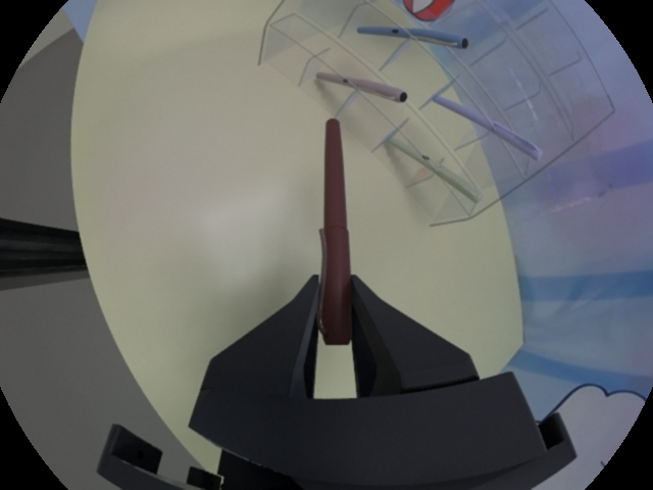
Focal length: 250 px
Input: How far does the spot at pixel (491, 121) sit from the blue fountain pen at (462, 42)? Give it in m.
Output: 0.089
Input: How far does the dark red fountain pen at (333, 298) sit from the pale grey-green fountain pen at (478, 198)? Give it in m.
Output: 0.186
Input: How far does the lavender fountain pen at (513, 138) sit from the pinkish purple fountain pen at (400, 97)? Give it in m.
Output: 0.116
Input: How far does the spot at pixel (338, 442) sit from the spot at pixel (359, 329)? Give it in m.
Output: 0.070
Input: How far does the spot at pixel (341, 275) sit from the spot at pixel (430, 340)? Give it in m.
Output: 0.059
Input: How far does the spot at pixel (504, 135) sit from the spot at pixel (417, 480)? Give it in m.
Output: 0.260
